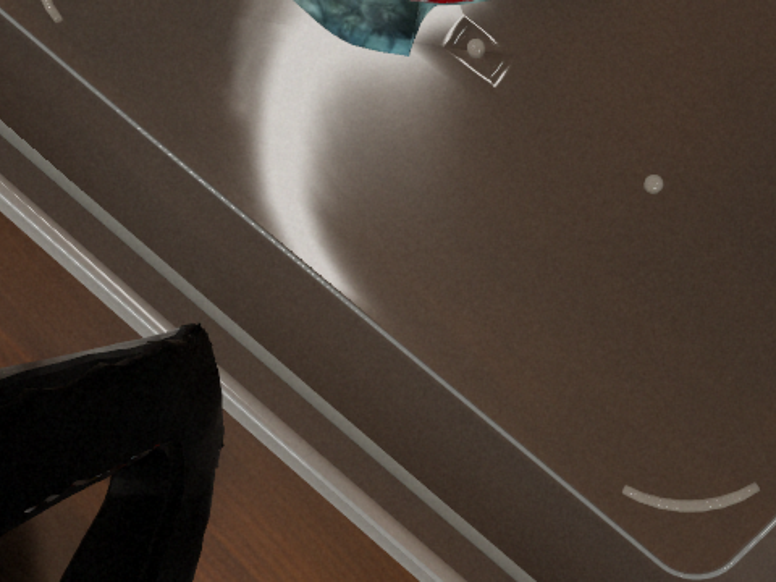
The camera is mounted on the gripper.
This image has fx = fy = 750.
Operator: Does the TCP fall short of the spot at pixel (44,288) after 300 mm along its heading? Yes or no?
Robot: no
Operator: left/right distance from the fingertips to the spot at pixel (44,288)
In millimeters, please.
Robot: left 128 mm
Operator: What's the distance between the gripper's fingertips and the spot at pixel (23,346) in millimeters?
Robot: ~193 mm
